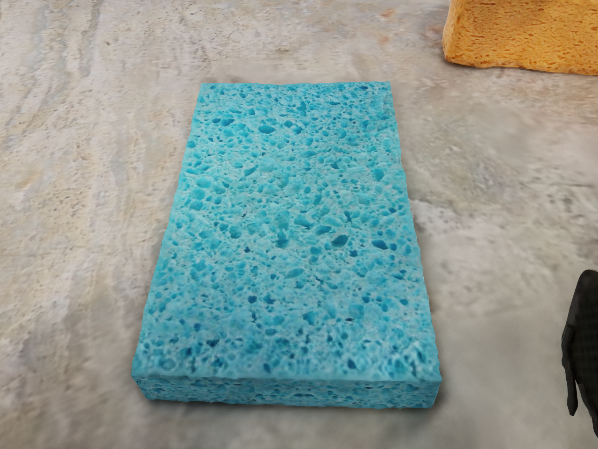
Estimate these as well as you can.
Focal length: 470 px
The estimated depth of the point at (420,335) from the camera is 4.7 in.
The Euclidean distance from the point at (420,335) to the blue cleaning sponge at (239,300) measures 1.9 in.
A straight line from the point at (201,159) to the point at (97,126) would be 2.6 in long.
